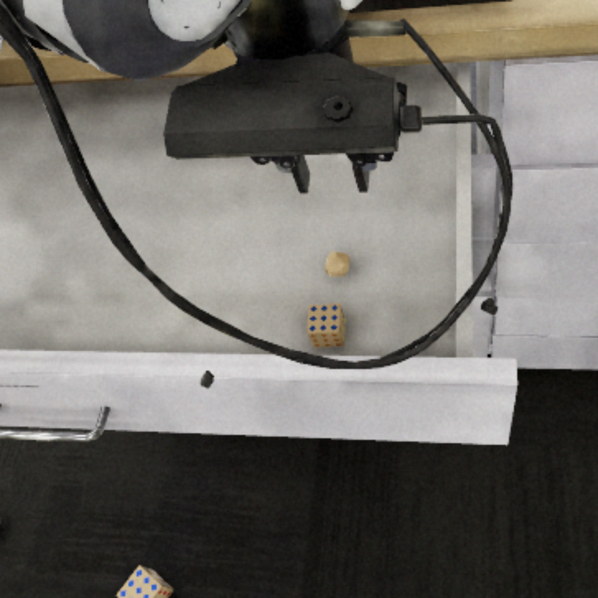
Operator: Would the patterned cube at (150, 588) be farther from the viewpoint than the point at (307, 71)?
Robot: Yes
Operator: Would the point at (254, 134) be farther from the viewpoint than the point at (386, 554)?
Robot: No
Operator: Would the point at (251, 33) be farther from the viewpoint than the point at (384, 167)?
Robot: No
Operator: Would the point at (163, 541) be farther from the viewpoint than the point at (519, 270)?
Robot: Yes
